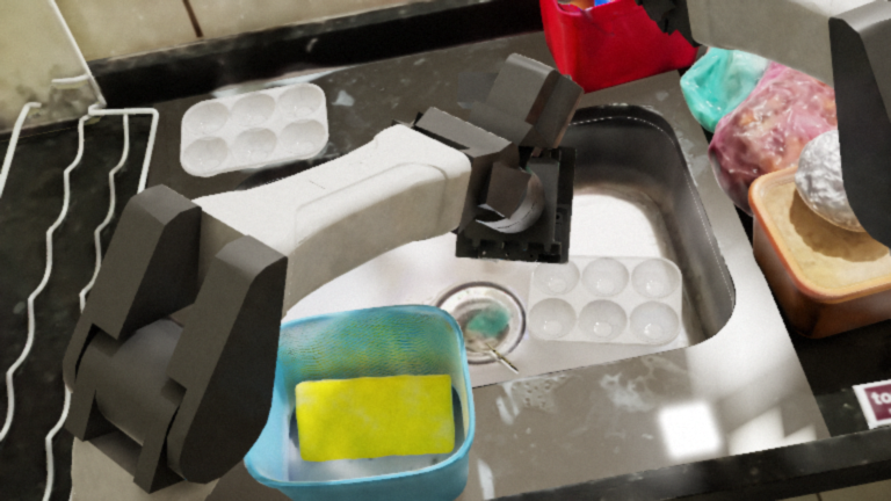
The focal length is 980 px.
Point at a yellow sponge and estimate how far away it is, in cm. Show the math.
Position in the image: (426, 406)
Endpoints: (297, 422), (453, 411)
Size in pixels = √((453 − 297)² + (422 − 411)²) = 156 px
Actual size ≈ 12.2 cm
Depth = focal length × actual size ÷ size in pixels = 980 × 12.2 ÷ 156 = 76.6 cm
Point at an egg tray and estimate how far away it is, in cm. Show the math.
Position in the image: (601, 304)
Endpoints: (528, 296), (681, 303)
Size in pixels = √((681 − 528)² + (303 − 296)²) = 153 px
Actual size ≈ 15.3 cm
Depth = focal length × actual size ÷ size in pixels = 980 × 15.3 ÷ 153 = 98.0 cm
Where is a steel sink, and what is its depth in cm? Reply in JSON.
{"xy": [622, 159], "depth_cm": 106.6}
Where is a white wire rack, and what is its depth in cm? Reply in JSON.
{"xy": [100, 96], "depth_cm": 103.6}
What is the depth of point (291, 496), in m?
0.708
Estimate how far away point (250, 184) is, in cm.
100.2
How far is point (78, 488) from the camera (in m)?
0.510
